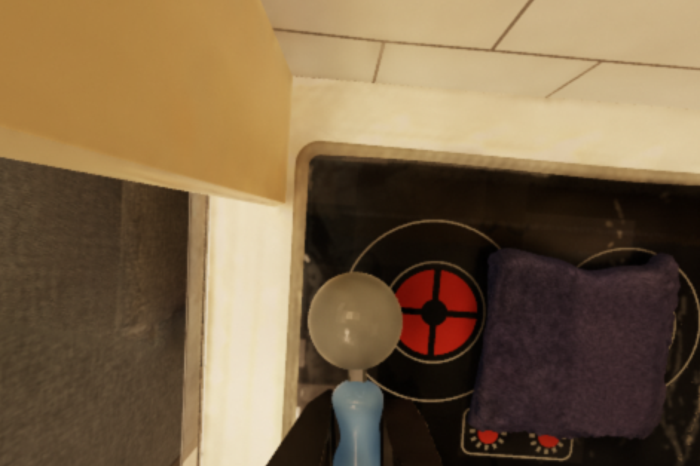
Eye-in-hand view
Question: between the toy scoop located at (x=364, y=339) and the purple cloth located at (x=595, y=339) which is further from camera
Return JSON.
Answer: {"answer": "purple cloth"}

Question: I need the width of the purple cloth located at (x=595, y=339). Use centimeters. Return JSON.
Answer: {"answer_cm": 10.1}

